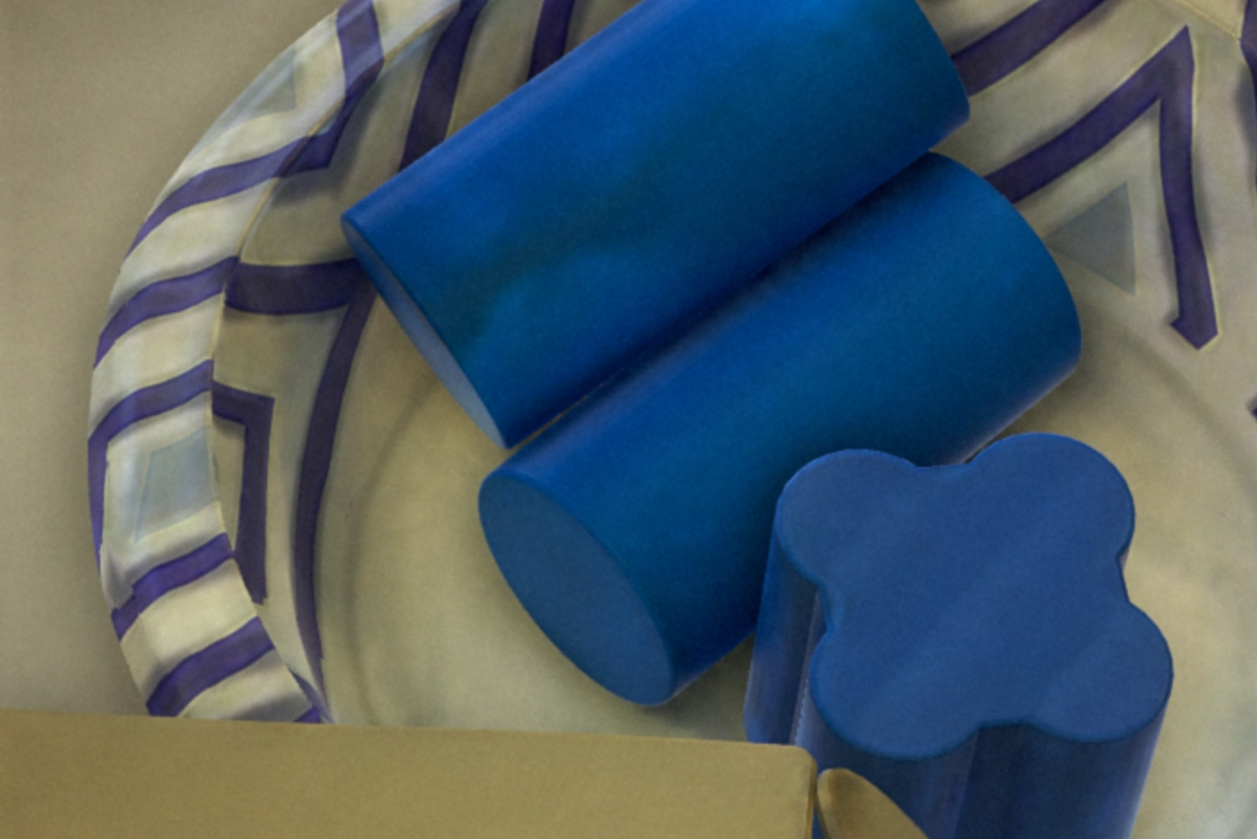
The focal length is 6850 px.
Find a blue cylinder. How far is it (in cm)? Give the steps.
Location: (553, 173)
Edge pixels: (576, 48), (743, 282)
Span in pixels = √((743 - 576)² + (282 - 48)²) = 287 px
Physical span ≈ 2.9 cm
Distance = focal length × physical span / span in pixels = 6850 × 2.9 / 287 = 69.2 cm
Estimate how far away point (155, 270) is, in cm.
68.4
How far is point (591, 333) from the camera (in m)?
0.688
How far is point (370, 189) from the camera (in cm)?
70.5
